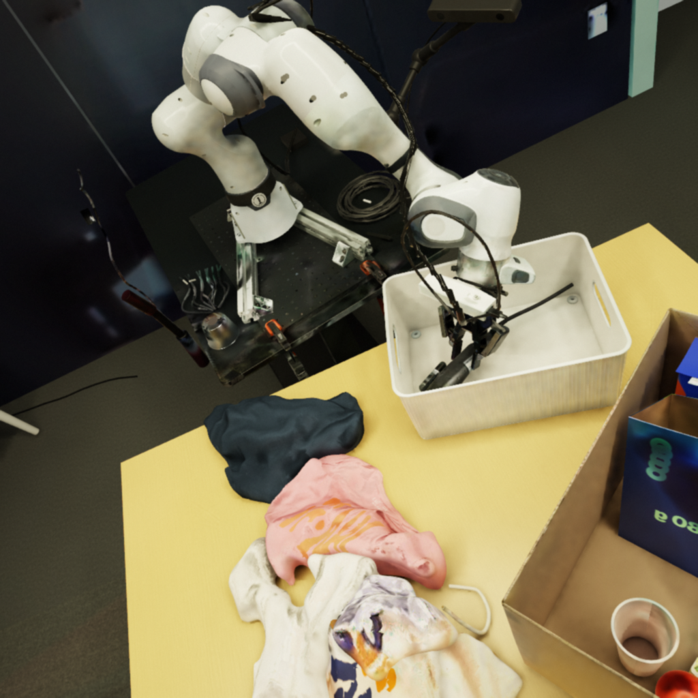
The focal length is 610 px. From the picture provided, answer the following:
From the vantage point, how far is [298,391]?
1300mm

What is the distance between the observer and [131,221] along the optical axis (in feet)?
7.834

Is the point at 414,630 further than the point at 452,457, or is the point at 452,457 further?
the point at 452,457

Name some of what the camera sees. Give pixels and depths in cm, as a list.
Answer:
- steel cup (213, 328): 136.7 cm
- navy blue shirt (256, 446): 115.1 cm
- white cloth (284, 671): 91.5 cm
- pink shirt (324, 502): 108.5 cm

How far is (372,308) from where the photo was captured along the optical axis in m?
2.443

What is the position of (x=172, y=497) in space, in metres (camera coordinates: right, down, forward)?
(-0.353, 0.297, 1.224)

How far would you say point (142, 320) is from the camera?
270.8 cm

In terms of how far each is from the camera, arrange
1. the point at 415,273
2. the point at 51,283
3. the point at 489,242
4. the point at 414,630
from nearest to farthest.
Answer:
the point at 414,630 → the point at 489,242 → the point at 415,273 → the point at 51,283

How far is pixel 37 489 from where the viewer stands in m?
2.369

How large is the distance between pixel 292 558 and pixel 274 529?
5.6 cm

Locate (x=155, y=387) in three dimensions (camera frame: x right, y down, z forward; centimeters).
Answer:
(-80.2, 16.0, 253.1)

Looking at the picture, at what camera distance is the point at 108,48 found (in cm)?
197.5

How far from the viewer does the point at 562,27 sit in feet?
8.073

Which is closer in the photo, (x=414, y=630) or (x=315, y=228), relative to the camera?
(x=414, y=630)

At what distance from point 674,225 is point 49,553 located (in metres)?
2.545

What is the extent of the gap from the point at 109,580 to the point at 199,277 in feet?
3.676

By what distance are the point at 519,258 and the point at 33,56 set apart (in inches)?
67.93

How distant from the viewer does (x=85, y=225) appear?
7.664 feet
